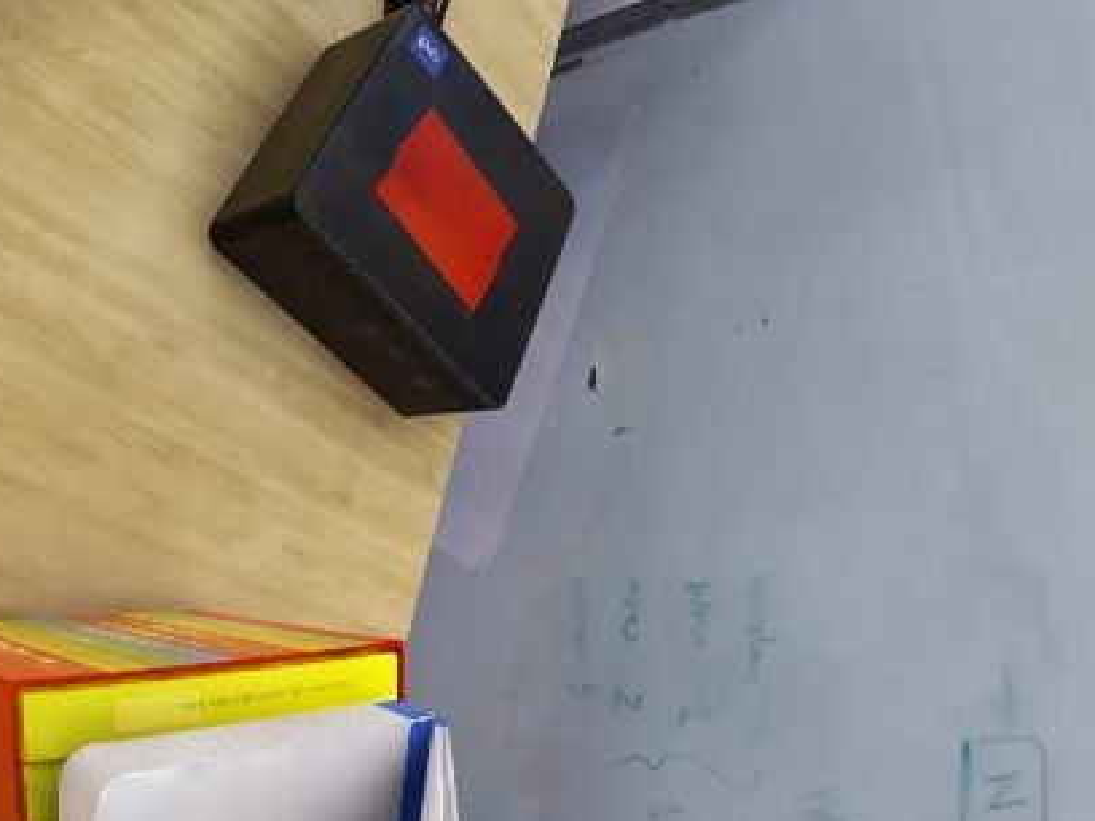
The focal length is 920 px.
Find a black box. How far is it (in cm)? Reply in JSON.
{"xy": [422, 237], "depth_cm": 30.6}
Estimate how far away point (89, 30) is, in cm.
26.5
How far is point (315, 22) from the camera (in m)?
0.337
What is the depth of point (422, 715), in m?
0.210
